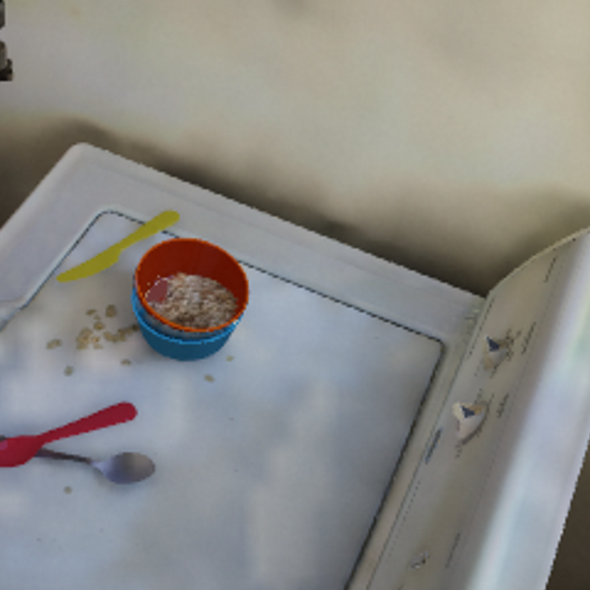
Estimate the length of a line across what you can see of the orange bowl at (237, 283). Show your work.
Real span ≈ 11.7 cm
Opposite edges: (138, 285), (247, 285)
Span in the image = 247 - 138 = 109 px
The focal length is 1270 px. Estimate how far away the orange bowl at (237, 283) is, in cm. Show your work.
Depth = focal length · real span / span in the image = 1270 · 11.7 / 109 = 136.3 cm
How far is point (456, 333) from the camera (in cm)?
146.2
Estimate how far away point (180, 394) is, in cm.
132.5
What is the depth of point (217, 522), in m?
1.233
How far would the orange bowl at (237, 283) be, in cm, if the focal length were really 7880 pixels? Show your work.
Depth = focal length · real span / span in the image = 7880 · 11.7 / 109 = 845.8 cm
